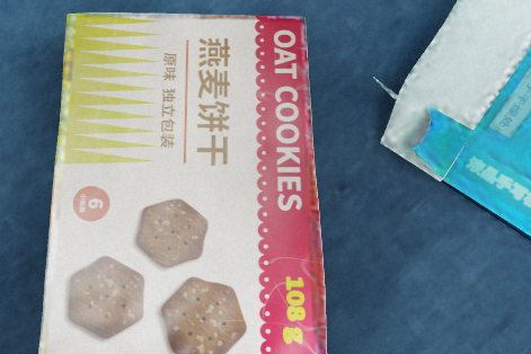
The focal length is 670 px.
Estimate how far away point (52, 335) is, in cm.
23.4
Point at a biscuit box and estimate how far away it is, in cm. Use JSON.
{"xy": [166, 186], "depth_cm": 25.5}
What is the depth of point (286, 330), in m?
0.234
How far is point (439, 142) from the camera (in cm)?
30.7
